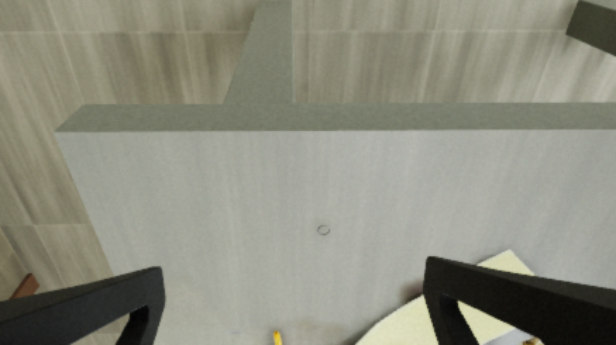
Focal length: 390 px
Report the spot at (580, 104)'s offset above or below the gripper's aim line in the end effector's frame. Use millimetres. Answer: up: 44 mm
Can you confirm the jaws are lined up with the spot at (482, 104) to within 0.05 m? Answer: no
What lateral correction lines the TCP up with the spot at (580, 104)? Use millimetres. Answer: right: 185 mm
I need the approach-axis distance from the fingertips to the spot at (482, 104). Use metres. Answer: 0.142 m
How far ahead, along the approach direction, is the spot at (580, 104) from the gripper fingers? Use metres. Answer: 0.142 m
